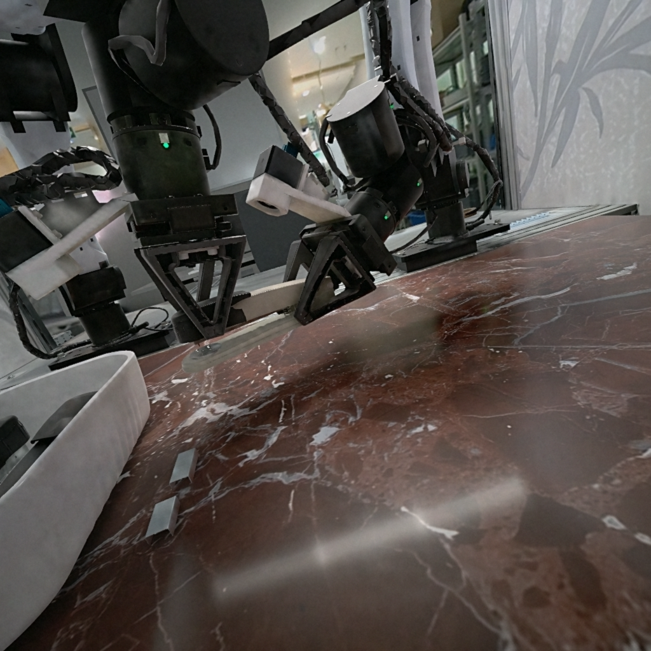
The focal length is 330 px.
Between the point at (392, 241) and the point at (193, 634), the one lying at greater depth is the point at (392, 241).
Between the point at (377, 597) and the point at (430, 286), the one lying at greater depth is the point at (430, 286).
Between the point at (565, 531) and the point at (500, 229), the one lying at greater depth is the point at (500, 229).
